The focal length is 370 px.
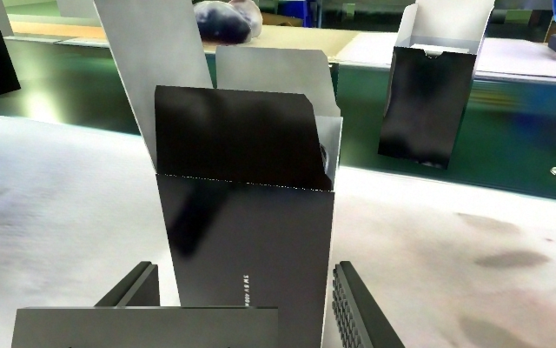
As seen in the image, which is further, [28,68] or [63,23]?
[63,23]

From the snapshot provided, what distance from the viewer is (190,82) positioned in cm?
17.2

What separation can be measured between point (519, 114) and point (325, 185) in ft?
1.665

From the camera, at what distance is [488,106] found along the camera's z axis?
1.776 feet

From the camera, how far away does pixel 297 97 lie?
0.402 feet

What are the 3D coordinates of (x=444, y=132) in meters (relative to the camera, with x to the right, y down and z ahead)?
(0.162, -0.040, 0.361)

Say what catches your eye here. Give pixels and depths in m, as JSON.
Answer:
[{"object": "black box", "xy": [448, 80], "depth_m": 0.339}]

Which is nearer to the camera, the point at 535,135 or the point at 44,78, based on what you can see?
the point at 535,135

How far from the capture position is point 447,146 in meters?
0.366

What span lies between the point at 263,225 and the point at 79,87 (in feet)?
1.984

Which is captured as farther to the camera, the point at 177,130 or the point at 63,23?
the point at 63,23

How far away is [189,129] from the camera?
13.3cm

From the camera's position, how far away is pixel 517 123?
0.484 metres

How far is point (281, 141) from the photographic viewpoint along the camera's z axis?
128 mm

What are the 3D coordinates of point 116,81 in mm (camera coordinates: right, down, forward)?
(-285, -163, 653)

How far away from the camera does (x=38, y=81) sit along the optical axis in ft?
2.144
